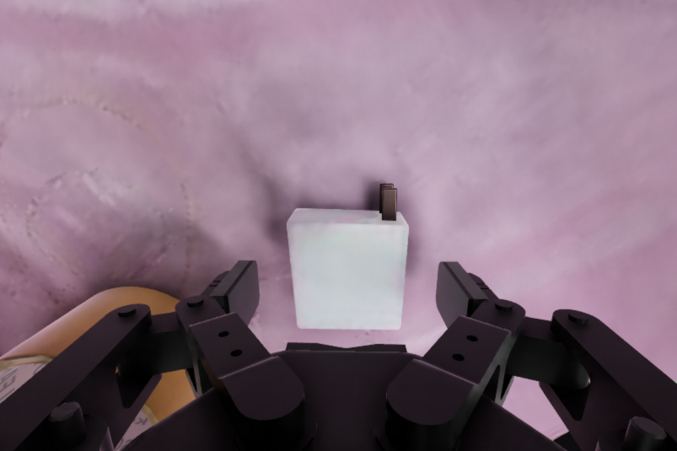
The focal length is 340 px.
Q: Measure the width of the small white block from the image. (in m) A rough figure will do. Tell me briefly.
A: Looks like 0.05 m.
